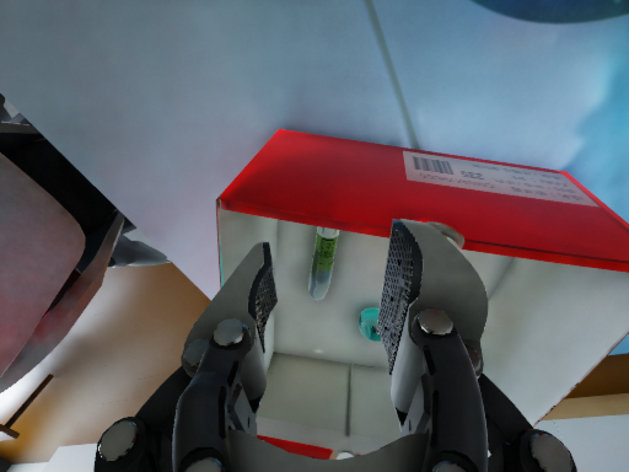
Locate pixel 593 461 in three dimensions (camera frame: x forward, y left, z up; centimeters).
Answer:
(133.6, -116.7, -94.1)

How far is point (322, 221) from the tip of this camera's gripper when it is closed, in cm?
1.5

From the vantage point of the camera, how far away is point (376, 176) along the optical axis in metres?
0.183

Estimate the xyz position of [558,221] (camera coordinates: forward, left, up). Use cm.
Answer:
(16.0, -12.2, 0.7)

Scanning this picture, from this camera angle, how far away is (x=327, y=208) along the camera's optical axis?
0.149 meters

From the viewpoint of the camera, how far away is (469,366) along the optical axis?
0.068m

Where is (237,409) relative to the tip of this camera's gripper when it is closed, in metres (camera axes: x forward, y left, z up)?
(-0.061, 0.023, -0.035)

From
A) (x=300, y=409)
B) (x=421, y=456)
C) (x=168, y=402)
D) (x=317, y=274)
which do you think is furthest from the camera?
(x=300, y=409)

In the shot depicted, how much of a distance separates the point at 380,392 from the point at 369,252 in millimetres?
175

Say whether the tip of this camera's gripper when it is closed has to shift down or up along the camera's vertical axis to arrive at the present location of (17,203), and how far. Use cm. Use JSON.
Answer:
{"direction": "up", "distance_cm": 3.1}

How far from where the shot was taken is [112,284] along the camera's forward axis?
1.555 metres

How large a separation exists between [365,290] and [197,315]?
1.480 m

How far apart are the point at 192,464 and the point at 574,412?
80.75 inches

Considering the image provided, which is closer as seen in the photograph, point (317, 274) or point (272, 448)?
point (272, 448)

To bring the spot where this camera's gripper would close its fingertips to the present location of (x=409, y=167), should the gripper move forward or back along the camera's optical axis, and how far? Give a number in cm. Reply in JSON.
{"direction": "forward", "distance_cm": 6.4}

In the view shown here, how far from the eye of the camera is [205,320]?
0.316 ft

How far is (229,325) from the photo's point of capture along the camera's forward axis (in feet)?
0.274

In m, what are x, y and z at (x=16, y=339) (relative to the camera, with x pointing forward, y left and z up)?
(0.233, 0.217, -0.076)

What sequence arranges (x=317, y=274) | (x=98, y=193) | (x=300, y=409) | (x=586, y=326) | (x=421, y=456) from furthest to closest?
(x=98, y=193) > (x=300, y=409) > (x=317, y=274) > (x=586, y=326) > (x=421, y=456)

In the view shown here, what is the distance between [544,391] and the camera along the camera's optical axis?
20.8 centimetres

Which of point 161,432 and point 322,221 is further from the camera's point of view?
point 322,221

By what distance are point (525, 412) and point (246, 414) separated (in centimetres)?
23.1

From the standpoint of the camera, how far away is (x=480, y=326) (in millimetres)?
85

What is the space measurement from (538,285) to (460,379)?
209mm

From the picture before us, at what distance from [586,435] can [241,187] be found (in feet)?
6.481

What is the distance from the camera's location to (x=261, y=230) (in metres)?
0.229

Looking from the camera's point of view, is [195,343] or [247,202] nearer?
[195,343]
